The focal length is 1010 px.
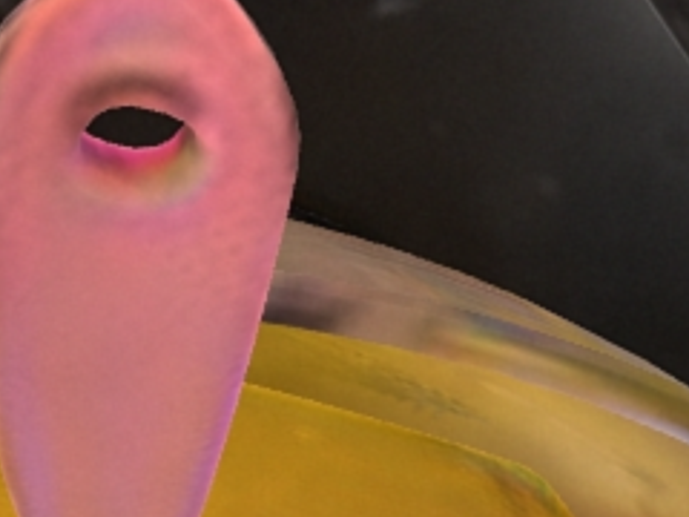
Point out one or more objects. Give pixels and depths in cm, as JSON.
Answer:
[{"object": "pink spatula", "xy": [116, 291], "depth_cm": 6.3}]

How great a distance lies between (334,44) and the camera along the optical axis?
202mm

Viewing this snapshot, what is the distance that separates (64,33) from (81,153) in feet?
0.034

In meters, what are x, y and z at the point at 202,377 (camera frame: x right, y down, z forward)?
(-0.010, 0.009, 0.073)

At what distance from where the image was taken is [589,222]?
0.772 feet

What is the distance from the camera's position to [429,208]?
22.6 cm

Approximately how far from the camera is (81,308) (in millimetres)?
64

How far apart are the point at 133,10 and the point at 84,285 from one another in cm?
2.2

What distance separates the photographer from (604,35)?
212 mm

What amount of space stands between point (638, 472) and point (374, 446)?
0.044 metres

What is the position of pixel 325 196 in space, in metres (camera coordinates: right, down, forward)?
(-0.005, -0.013, 0.219)

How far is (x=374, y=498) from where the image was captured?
0.674 ft

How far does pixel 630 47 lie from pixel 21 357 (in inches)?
6.80

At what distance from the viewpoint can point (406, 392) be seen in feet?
0.650

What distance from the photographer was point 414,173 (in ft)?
0.723
